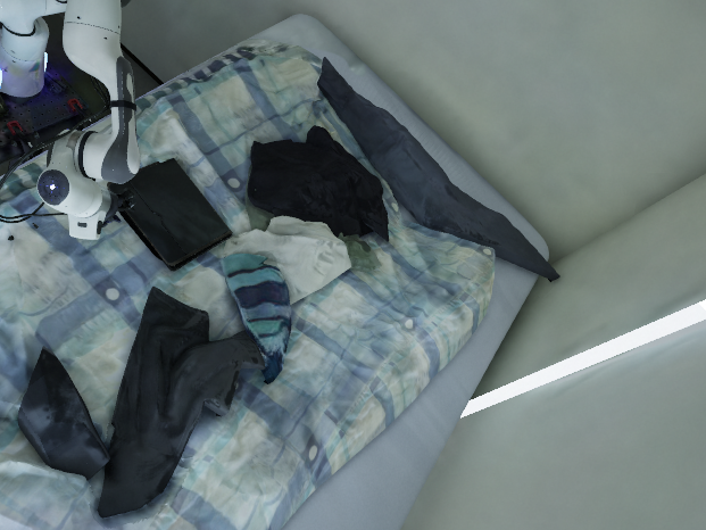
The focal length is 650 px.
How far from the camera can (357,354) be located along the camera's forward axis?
180.2cm

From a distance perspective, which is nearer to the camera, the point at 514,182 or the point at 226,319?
the point at 226,319

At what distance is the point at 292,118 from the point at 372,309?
28.17 inches

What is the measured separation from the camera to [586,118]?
2227 mm

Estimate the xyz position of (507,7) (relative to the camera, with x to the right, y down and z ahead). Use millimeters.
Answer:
(511, -850, 2128)

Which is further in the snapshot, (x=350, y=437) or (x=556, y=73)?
(x=556, y=73)

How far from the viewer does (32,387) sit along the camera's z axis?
1.338 metres

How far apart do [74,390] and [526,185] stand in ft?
5.855

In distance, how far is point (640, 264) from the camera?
6.546 feet

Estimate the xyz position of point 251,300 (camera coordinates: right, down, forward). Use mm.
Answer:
(-270, 95, 1738)

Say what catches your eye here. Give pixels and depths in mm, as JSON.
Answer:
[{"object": "white cloth", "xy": [317, 262], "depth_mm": 1845}, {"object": "dark blue grey clothing", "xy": [422, 180], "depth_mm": 2230}, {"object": "teal striped cloth", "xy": [248, 289], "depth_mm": 1747}, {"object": "black clothing", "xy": [280, 174], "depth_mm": 1940}]

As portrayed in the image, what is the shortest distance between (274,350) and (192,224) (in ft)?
1.440

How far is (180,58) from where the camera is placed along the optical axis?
3008mm

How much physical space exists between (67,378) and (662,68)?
1.887 meters

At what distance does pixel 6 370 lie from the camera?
4.484 ft

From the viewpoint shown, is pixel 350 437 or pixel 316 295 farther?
pixel 316 295

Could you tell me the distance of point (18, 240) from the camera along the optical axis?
153.0cm

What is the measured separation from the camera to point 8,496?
1.234 m
